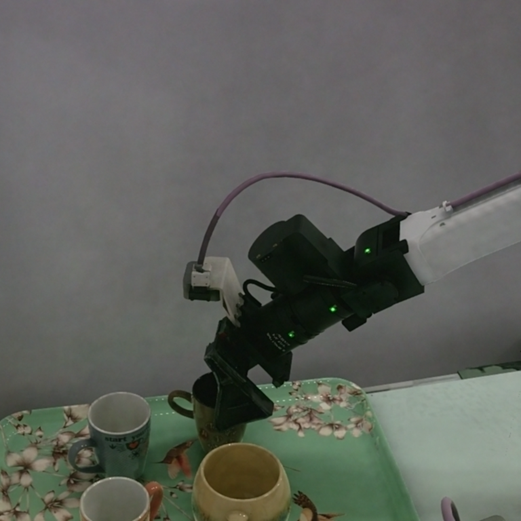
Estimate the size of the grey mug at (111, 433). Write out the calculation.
True span ≈ 9.3 cm
Edges: (103, 474), (120, 392)
Span in the image = √((120 − 103)² + (474 − 392)²) = 84 px
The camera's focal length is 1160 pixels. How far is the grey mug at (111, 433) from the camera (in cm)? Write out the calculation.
Distance from the camera = focal length × true span / span in the image = 1160 × 9.3 / 84 = 128.4 cm
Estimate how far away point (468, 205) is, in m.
1.138
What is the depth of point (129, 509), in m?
1.206
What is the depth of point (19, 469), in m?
1.318
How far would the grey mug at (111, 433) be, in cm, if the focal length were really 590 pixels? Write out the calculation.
Distance from the camera = focal length × true span / span in the image = 590 × 9.3 / 84 = 65.3 cm
